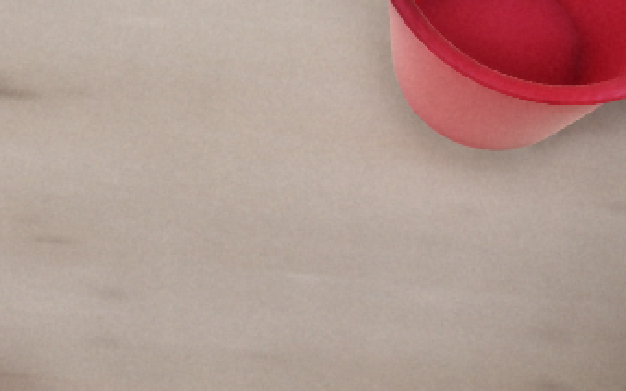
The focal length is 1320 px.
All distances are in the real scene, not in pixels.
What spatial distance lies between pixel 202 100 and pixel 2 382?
8.9 cm

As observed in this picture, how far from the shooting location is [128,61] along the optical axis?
35.0cm

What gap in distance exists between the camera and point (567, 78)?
35.2 centimetres

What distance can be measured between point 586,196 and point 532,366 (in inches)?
1.85

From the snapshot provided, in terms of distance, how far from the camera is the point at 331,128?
348 millimetres

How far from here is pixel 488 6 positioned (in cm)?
35.6

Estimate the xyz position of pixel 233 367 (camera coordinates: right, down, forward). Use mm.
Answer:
(-20, 43, 331)

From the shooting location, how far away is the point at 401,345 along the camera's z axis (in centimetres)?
33.5

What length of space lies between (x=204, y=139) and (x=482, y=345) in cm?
8.9

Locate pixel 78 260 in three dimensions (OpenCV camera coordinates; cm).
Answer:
(-6.0, 1.7, 33.6)

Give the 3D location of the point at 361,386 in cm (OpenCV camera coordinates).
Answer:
(1.2, 4.8, 33.2)

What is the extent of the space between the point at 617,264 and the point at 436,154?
0.054 meters

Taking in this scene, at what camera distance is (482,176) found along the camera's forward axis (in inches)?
13.67

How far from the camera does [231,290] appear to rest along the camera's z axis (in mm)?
336

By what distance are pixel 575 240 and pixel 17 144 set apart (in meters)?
0.147

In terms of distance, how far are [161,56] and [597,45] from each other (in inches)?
4.48

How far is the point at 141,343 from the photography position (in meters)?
0.331

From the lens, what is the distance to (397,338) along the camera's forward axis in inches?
13.19
